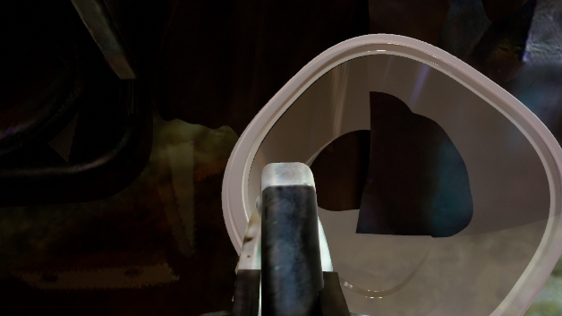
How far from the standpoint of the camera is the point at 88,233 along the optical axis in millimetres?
362

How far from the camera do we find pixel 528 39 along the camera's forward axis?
0.360m

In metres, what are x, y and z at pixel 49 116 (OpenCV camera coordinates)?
(-0.138, -0.025, 0.347)

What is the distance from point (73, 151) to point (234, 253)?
11.3 cm

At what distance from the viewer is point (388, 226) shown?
362mm

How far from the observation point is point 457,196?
1.177ft

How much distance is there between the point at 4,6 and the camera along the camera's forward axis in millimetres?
378

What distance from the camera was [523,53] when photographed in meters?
0.357

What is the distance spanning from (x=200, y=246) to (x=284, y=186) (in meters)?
0.183

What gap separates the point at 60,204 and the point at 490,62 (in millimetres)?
281

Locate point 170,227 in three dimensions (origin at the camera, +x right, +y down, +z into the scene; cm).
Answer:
(-6.9, 4.4, 36.5)

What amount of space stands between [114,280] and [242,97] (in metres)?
0.142

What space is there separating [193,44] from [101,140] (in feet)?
0.264

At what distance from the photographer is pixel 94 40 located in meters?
0.307

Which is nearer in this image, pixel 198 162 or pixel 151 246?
pixel 151 246

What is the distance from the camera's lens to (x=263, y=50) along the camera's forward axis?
1.268 feet

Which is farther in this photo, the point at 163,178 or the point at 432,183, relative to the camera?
the point at 163,178

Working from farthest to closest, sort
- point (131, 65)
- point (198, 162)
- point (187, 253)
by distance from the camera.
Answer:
point (198, 162) > point (187, 253) > point (131, 65)

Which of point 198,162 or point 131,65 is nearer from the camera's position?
point 131,65

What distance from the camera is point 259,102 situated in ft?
1.271

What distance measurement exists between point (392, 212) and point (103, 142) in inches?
7.03

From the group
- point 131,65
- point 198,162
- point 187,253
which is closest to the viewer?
point 131,65

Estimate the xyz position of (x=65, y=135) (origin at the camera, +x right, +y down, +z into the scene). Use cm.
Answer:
(-12.7, -1.3, 34.3)
